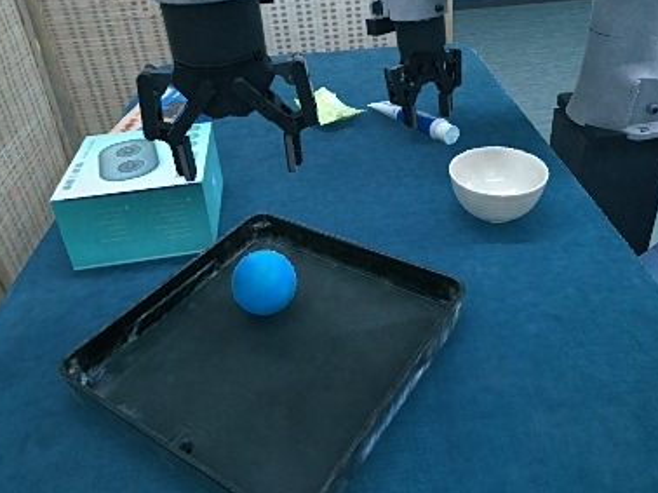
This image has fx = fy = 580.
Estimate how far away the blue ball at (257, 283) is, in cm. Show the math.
Physical size ≈ 6.2 cm
Edge pixels: (231, 283), (295, 283)
Apparent size = 295 - 231 = 64 px
Depth = focal length × physical size / apparent size = 580 × 6.2 / 64 = 56.2 cm
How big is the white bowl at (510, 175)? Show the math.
Physical size ≈ 10.8 cm
Edge pixels: (452, 184), (546, 184)
Apparent size = 546 - 452 = 94 px
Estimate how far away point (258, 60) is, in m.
0.471
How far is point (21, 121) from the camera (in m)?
1.256
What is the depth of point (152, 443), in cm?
45.3
